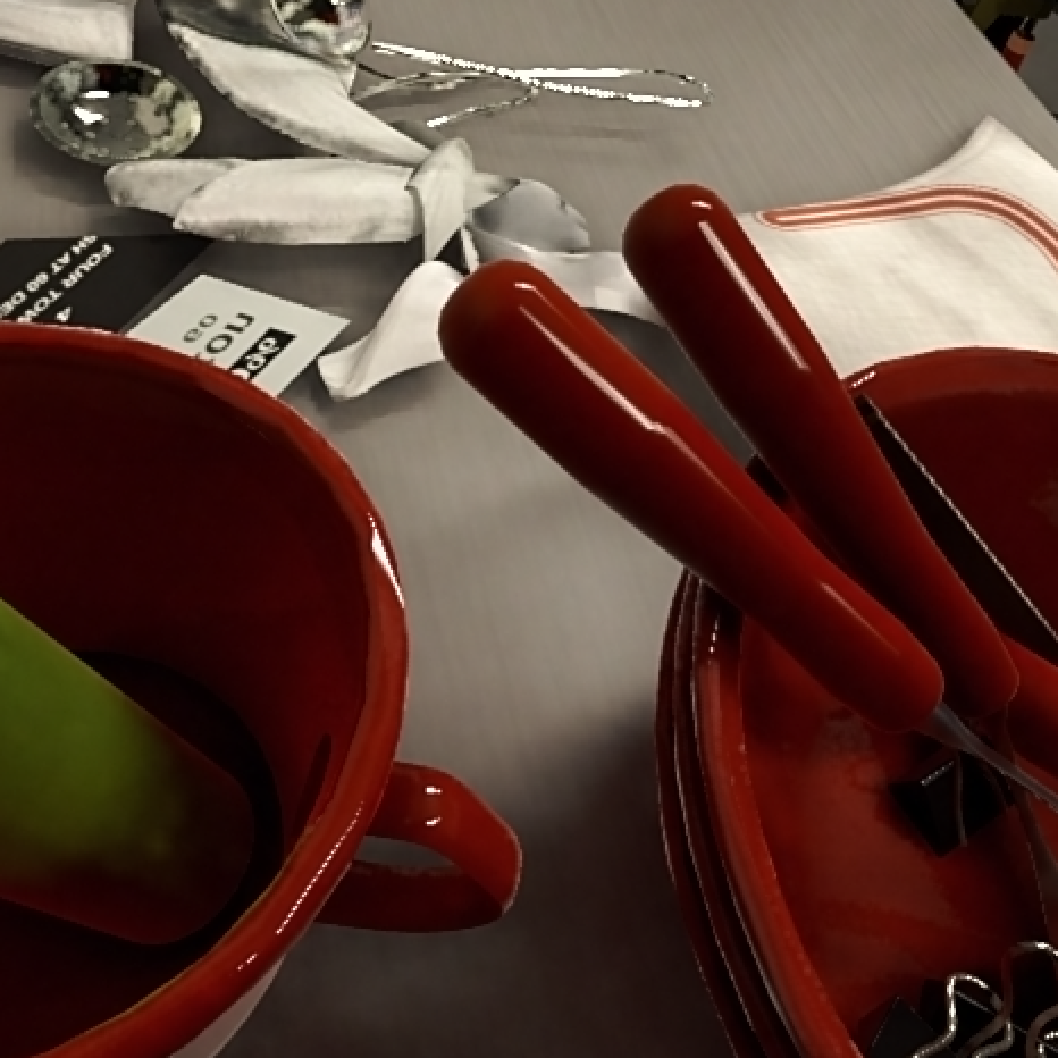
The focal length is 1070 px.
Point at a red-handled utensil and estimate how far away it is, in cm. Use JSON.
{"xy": [818, 437], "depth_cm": 15.2}
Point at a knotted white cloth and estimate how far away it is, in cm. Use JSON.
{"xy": [437, 185], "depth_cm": 26.2}
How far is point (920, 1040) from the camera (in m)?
0.159
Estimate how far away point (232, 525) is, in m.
0.152
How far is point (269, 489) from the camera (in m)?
0.141
